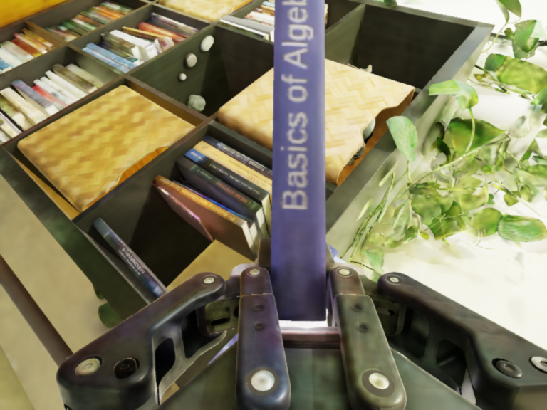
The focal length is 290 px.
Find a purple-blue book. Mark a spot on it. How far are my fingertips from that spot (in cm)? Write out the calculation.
Where the fingertips would meet: pixel (292, 252), depth ~ 16.7 cm
Purple-blue book: pixel (305, 111), depth ~ 13.4 cm
Forward = object depth - fingertip depth = 13.4 - 16.7 = -3.3 cm
Right of the fingertips ~ 0.4 cm
Down from the fingertips ~ -7.1 cm
Distance = sqrt(forward**2 + right**2 + down**2) = sqrt((-3.3)**2 + 0.4**2 + (-7.1)**2) = 7.8 cm
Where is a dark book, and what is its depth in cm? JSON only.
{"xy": [236, 202], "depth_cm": 56.8}
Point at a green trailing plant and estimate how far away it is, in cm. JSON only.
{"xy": [497, 125], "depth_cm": 70.2}
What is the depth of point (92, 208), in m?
0.543
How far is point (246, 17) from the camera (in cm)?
101.5
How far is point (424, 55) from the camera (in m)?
0.923
